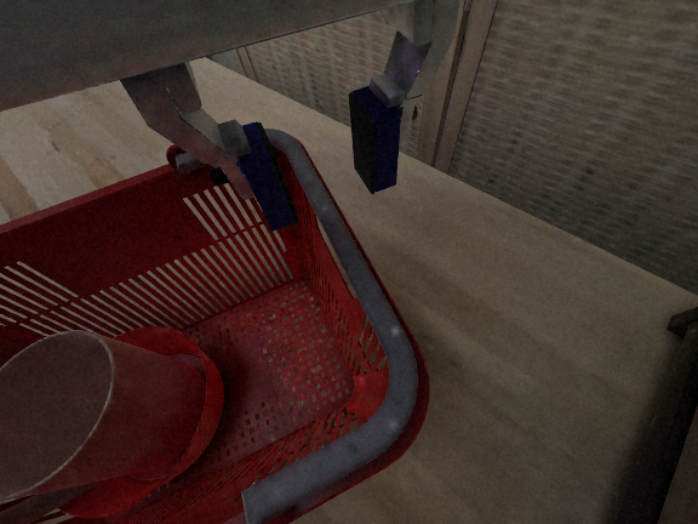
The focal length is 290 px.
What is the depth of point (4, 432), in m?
0.163
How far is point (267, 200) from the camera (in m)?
0.101
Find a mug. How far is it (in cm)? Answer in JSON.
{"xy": [18, 444], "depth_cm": 16.7}
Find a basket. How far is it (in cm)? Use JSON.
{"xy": [159, 217], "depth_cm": 19.6}
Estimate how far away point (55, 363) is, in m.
0.183
